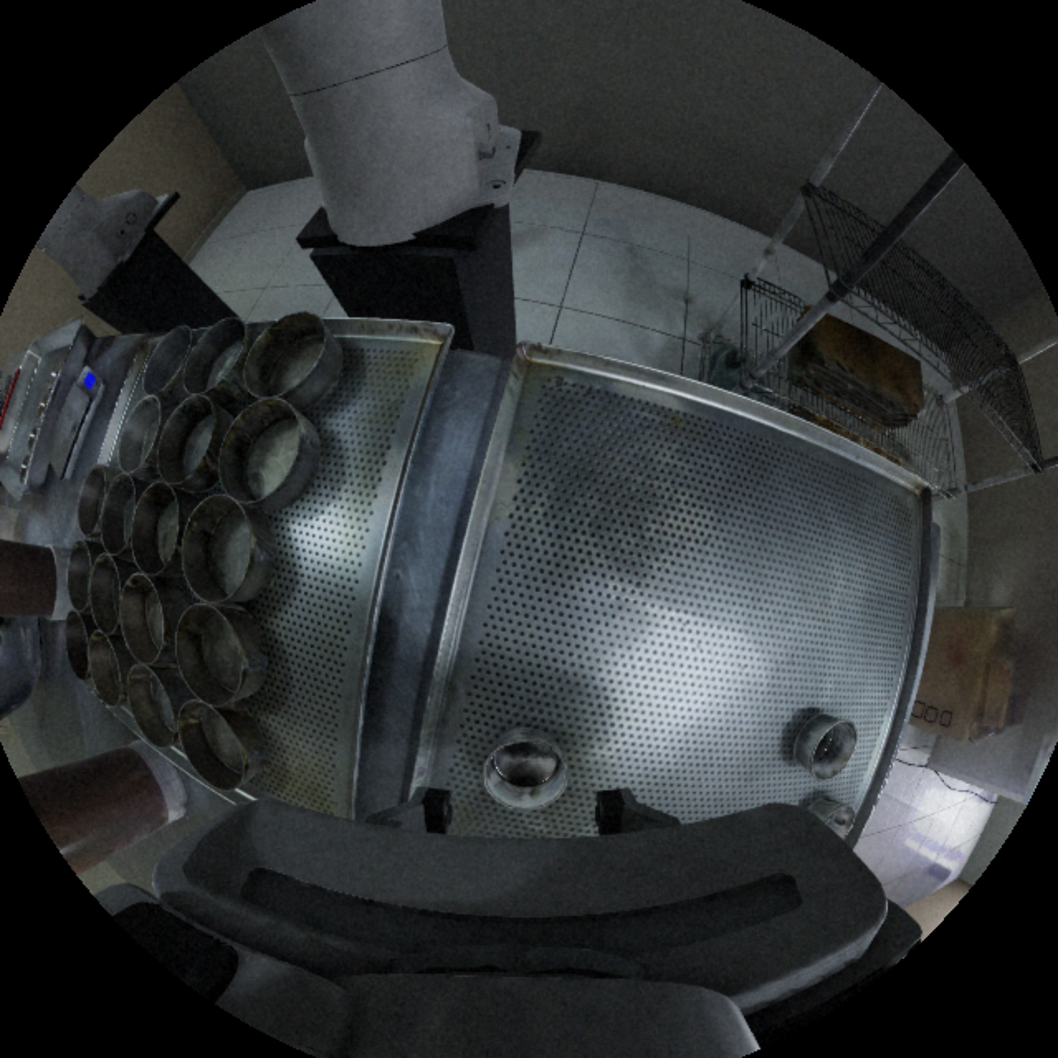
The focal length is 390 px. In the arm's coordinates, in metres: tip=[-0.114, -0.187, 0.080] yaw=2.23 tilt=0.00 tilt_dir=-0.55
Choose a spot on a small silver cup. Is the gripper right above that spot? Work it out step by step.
Small silver cup: pixel (521, 756)
Going straight down, the gripper lands at: (524, 761)
Gap right in the picture: about -0.002 m
Gap up in the picture: about 0.004 m
Picture right, in the arm's axes = (cos(yaw), sin(yaw)) = (cos(2.23), sin(2.23)) = (-0.612, 0.790)
Picture up, in the arm's axes = (-sin(yaw), cos(yaw)) = (-0.790, -0.612)
Move = gap right * picture right + gap up * picture up = -0.002 * (-0.612, 0.790) + 0.004 * (-0.790, -0.612) = (-0.002, -0.004) m
New position = tip + move = (-0.114, -0.187) + (-0.002, -0.004) = (-0.116, -0.191) m
Distance to move = sqrt((-0.002)^2 + (-0.004)^2) = 0.004 m
Lined up (within 0.02 m)? 0.004 < 0.02, so yes
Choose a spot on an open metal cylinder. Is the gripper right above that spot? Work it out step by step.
Open metal cylinder: pixel (202, 738)
Going straight down, the gripper lands at: (524, 761)
Gap right in the picture: about -0.231 m
Gap up in the picture: about -0.022 m (measured parallel to the ground, though from here the point appears above the landing spot)
Picture right, in the arm's axes = (cos(yaw), sin(yaw)) = (cos(2.23), sin(2.23)) = (-0.612, 0.790)
Picture up, in the arm's axes = (-sin(yaw), cos(yaw)) = (-0.790, -0.612)
Move = gap right * picture right + gap up * picture up = -0.231 * (-0.612, 0.790) + (-0.022) * (-0.790, -0.612) = (0.159, -0.169) m
New position = tip + move = (-0.114, -0.187) + (0.159, -0.169) = (0.045, -0.356) m
Distance to move = sqrt(0.159^2 + (-0.169)^2) = 0.232 m
Lined up (within 0.02 m)? 0.232 >= 0.02, so no
